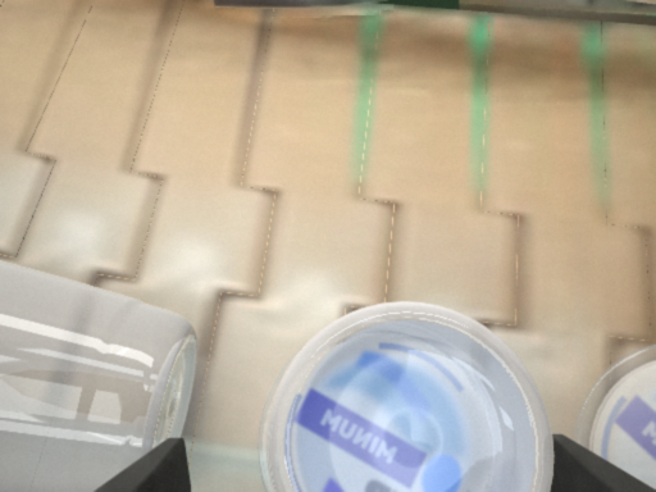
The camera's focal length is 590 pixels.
pixel (260, 212) z distance from camera (m) ... 0.186
camera depth of pixel (367, 122) (m) ... 0.195
pixel (645, 208) camera depth (m) ... 0.183
sensor-to-pixel (313, 7) distance (m) ... 0.202
